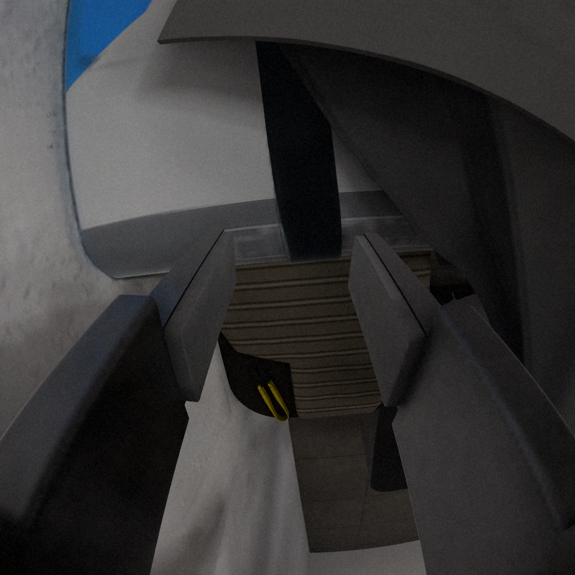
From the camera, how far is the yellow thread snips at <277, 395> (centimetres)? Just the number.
39.0

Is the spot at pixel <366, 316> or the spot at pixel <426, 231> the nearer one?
spot at pixel <366, 316>

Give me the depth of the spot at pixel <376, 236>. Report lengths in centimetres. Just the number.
8.3

